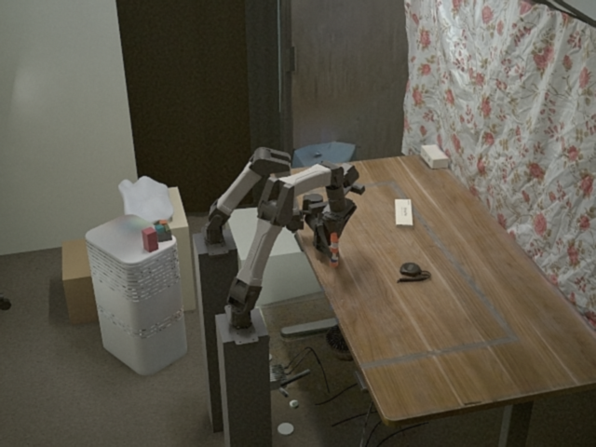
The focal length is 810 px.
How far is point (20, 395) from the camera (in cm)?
346.8
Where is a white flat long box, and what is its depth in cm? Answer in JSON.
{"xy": [404, 207], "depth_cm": 306.1}
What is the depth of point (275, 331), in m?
3.827
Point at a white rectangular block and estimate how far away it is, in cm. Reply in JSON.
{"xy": [435, 156], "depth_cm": 335.8}
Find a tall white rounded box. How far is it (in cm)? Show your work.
Location: (115, 255)
Opposite edges: (126, 214), (153, 374)
Apparent size = √((153 - 126)² + (374 - 214)²) = 162 px
Physical size ≈ 71.5 cm
Distance from the camera = focal length × physical size / apparent size = 810 × 71.5 / 162 = 357.5 cm
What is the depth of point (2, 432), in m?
3.281
